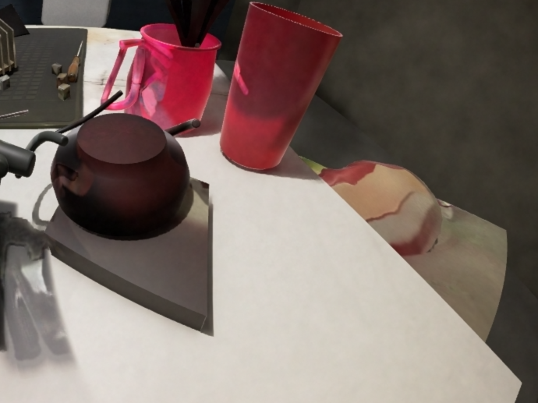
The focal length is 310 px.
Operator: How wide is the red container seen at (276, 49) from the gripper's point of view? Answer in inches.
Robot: 3.2
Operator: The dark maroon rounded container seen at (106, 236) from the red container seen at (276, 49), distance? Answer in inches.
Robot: 7.8
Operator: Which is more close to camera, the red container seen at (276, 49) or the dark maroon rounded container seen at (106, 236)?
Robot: dark maroon rounded container
